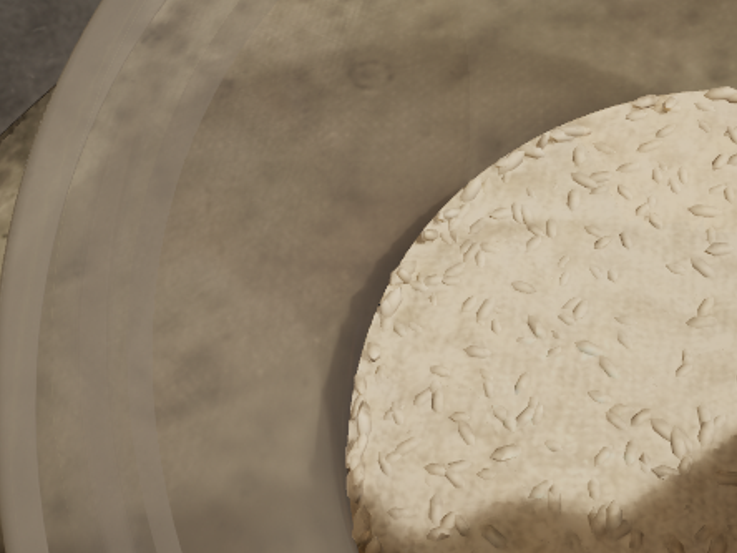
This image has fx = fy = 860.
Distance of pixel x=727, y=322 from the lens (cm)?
12.2 centimeters

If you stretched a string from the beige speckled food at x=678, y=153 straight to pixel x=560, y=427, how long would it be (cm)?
4.7 centimeters

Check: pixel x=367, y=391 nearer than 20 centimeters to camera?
yep

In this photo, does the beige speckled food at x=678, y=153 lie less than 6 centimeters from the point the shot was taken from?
nope

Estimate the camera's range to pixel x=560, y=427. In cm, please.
12.0 centimeters

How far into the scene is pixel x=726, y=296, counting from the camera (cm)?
12.3 centimeters

